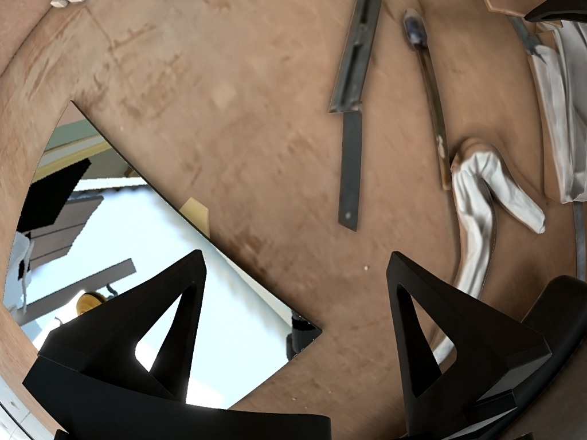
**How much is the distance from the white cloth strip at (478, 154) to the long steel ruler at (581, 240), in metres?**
0.258 metres

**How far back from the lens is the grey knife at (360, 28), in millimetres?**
182 millimetres

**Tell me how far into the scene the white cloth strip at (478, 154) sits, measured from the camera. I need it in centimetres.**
18.7 centimetres

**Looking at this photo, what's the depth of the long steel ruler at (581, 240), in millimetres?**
219 millimetres

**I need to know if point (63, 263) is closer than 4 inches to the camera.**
No

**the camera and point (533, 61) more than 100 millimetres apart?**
Yes

